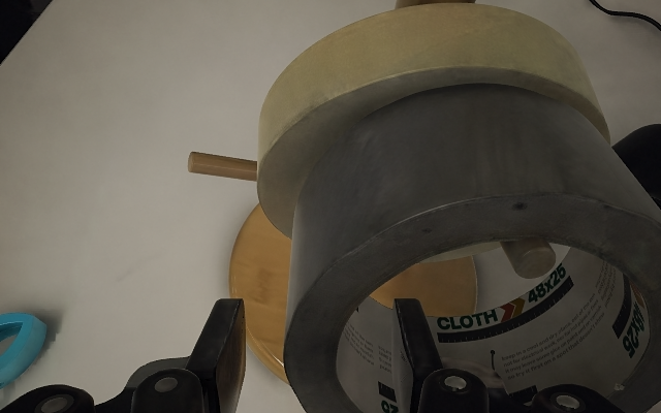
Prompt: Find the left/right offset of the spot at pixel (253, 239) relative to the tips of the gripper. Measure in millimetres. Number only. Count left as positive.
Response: +47

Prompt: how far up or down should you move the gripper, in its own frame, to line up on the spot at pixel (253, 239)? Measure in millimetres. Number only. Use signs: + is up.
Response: -51

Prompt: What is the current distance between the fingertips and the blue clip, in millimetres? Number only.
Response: 252

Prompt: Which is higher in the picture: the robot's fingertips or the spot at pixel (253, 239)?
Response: the spot at pixel (253, 239)

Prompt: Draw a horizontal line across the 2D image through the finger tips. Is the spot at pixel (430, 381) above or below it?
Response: below

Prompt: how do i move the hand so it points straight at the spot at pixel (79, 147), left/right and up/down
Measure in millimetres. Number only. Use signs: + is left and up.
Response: [+181, +1]

